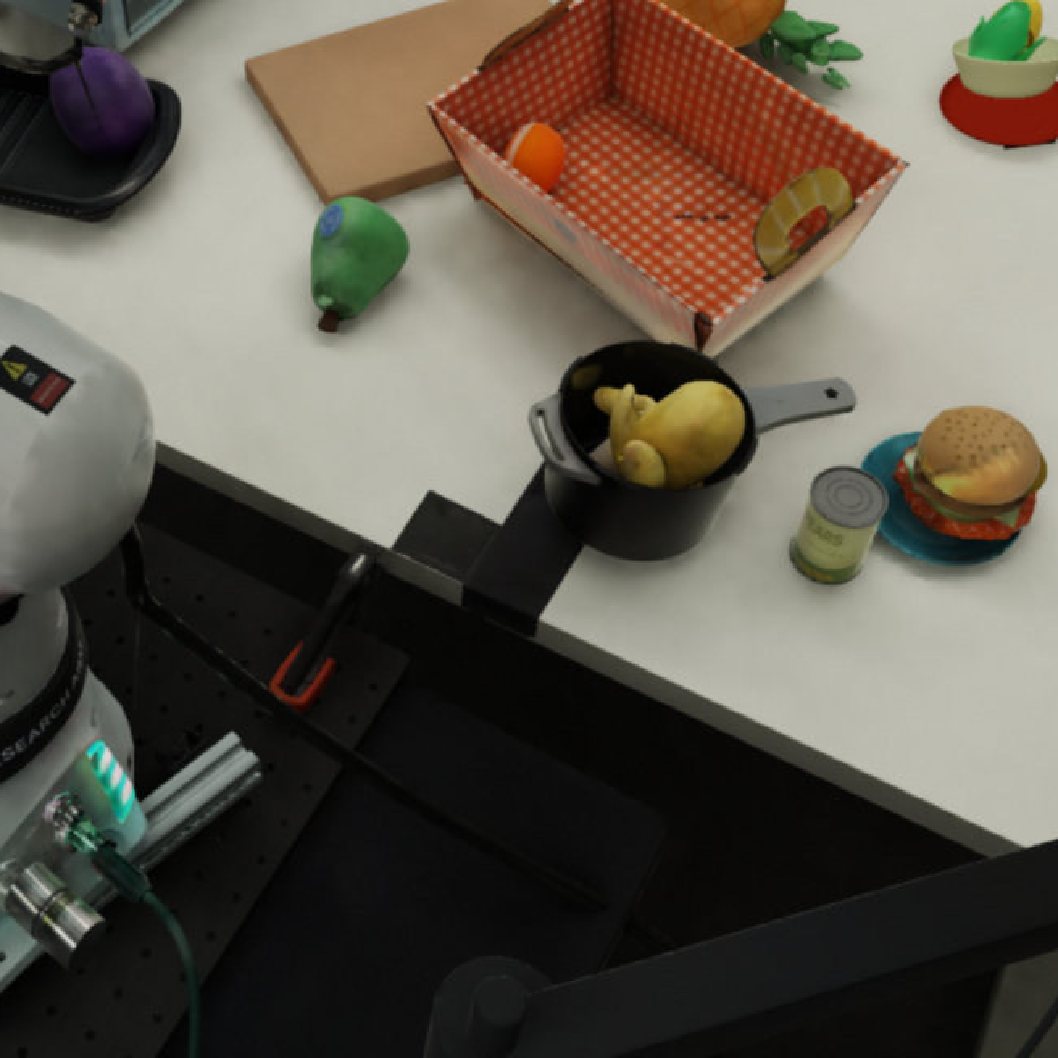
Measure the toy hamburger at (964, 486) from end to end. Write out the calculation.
Actual size ≈ 7.9 cm
Edge pixels: (946, 535), (995, 409)
Apparent size = sqrt((995 - 946)^2 + (535 - 409)^2) = 135 px
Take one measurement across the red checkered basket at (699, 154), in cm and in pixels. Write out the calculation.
Actual size ≈ 27.1 cm
Edge pixels: (498, 45), (817, 277)
Apparent size = sqrt((817 - 498)^2 + (277 - 45)^2) = 394 px
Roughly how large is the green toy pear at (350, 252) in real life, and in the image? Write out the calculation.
Actual size ≈ 7.5 cm
Edge pixels: (312, 295), (386, 213)
Apparent size = sqrt((386 - 312)^2 + (295 - 213)^2) = 110 px
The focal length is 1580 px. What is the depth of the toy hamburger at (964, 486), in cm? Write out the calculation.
Depth = focal length * actual size / apparent size = 1580 * 7.9 / 135 = 92.5 cm
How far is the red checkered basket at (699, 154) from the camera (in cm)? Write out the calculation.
Depth = focal length * actual size / apparent size = 1580 * 27.1 / 394 = 108.7 cm
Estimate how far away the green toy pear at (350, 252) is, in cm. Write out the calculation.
Depth = focal length * actual size / apparent size = 1580 * 7.5 / 110 = 107.7 cm
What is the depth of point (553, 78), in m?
1.133
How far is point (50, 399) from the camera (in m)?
0.561
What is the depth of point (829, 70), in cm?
119.3
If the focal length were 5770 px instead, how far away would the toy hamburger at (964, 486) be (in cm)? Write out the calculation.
Depth = focal length * actual size / apparent size = 5770 * 7.9 / 135 = 337.7 cm
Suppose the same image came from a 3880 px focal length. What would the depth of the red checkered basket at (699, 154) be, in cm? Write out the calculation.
Depth = focal length * actual size / apparent size = 3880 * 27.1 / 394 = 266.9 cm
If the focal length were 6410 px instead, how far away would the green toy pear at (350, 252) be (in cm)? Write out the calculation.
Depth = focal length * actual size / apparent size = 6410 * 7.5 / 110 = 437.0 cm
